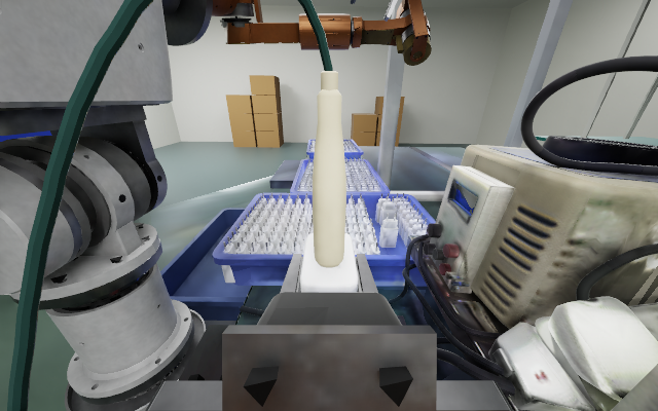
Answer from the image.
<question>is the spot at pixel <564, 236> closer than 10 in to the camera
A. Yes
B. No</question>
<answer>A. Yes</answer>
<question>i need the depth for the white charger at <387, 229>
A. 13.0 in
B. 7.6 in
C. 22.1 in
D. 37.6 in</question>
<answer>C. 22.1 in</answer>
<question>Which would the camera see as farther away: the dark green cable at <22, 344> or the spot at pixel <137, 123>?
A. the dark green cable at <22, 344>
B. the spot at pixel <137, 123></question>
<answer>B. the spot at pixel <137, 123></answer>
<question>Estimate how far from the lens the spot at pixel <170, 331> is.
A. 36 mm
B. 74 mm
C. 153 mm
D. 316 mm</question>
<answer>D. 316 mm</answer>
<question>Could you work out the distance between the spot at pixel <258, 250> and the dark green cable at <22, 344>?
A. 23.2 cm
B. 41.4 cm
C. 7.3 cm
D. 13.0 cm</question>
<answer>B. 41.4 cm</answer>
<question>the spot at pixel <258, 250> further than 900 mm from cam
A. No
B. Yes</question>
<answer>A. No</answer>
